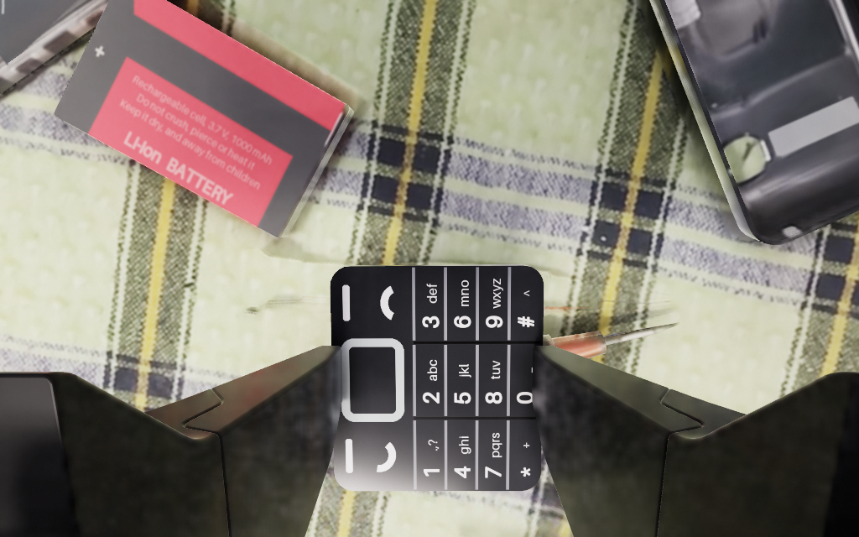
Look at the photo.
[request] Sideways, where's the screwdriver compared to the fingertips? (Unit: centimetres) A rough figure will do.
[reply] right 5
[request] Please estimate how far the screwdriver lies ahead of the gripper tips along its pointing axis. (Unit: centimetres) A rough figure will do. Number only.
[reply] 5
